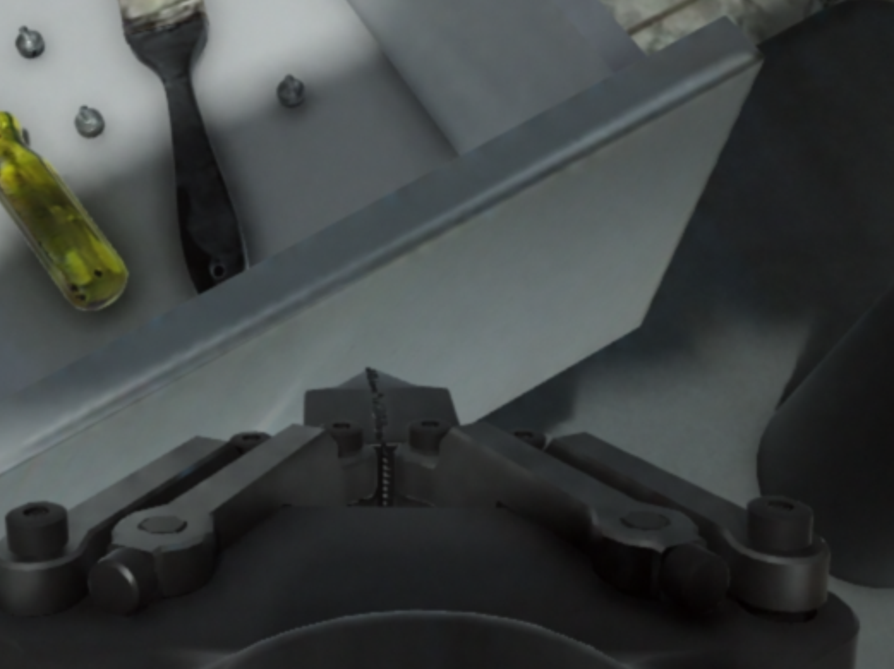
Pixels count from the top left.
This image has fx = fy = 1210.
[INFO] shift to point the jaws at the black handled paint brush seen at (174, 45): left by 3 inches, then up by 2 inches
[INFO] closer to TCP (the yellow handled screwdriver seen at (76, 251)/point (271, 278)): point (271, 278)
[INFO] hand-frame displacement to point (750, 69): right by 4 inches, then up by 2 inches, then forward by 2 inches
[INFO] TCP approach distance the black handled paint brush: 9 inches
